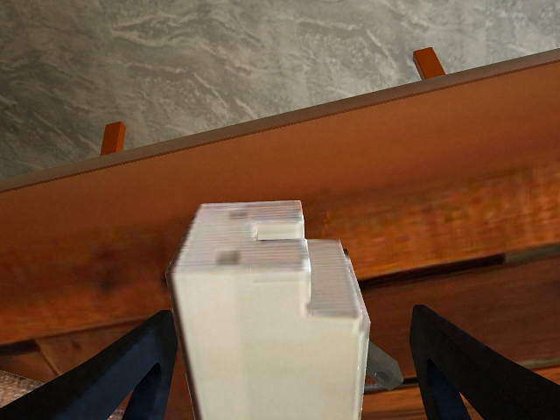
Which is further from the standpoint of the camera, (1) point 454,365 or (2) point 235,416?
(2) point 235,416

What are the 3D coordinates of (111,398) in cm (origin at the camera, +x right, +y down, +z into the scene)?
(-3.4, 3.8, 7.9)

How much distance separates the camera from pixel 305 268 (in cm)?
8.8

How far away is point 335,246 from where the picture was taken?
0.119 metres

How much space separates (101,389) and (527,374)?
0.079m

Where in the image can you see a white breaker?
(239, 313)

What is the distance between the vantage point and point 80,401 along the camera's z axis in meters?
0.069

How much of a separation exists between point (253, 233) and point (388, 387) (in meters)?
0.067

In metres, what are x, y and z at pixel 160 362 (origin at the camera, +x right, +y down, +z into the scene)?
(-0.032, 0.041, 0.105)

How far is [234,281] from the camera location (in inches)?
3.53

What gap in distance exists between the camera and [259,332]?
96 mm

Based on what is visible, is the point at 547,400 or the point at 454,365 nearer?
the point at 547,400

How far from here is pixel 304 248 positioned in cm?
9.5

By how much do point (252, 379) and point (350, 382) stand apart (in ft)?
0.085

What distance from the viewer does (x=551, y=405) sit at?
62mm

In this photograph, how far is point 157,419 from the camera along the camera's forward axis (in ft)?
0.335

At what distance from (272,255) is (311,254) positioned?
2.6 cm

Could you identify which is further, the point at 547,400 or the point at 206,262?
the point at 206,262
